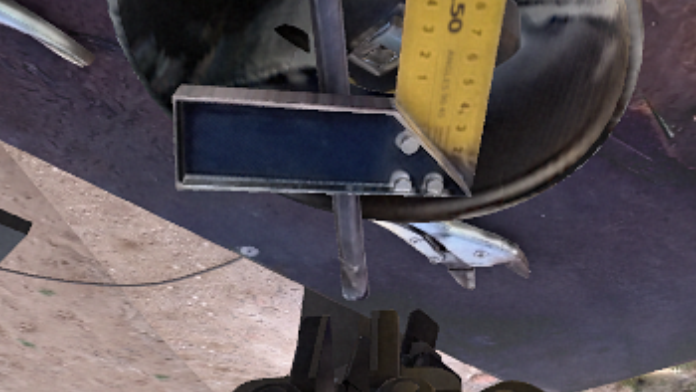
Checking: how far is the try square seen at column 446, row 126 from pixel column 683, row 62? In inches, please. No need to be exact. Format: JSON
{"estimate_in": 7}
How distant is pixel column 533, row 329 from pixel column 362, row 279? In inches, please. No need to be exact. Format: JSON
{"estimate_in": 15}
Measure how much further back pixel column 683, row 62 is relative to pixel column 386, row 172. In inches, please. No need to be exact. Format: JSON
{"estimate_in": 3}
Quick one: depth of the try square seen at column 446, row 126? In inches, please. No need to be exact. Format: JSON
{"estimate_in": 10}
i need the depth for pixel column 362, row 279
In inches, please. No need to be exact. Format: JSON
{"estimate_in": 11}
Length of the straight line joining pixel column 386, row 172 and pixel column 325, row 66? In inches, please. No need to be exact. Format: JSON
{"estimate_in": 2}
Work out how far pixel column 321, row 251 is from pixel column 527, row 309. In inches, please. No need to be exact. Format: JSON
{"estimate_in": 8}
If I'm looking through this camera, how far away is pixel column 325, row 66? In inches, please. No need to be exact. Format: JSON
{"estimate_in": 9}
